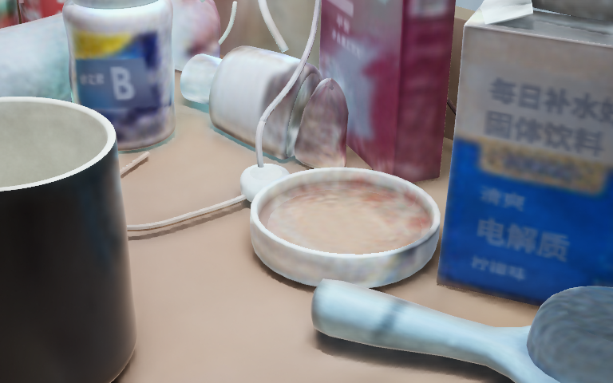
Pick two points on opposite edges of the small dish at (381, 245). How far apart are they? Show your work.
Physical size ≈ 9.2 cm
Opposite edges: (250, 224), (439, 230)
Apparent size = √((439 - 250)² + (230 - 224)²) = 189 px
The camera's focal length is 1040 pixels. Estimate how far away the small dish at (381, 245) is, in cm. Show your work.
Depth = focal length × physical size / apparent size = 1040 × 9.2 / 189 = 50.6 cm
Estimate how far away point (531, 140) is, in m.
0.448
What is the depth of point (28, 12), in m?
0.755
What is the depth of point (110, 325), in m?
0.414
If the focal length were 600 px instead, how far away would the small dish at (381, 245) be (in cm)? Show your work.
Depth = focal length × physical size / apparent size = 600 × 9.2 / 189 = 29.2 cm
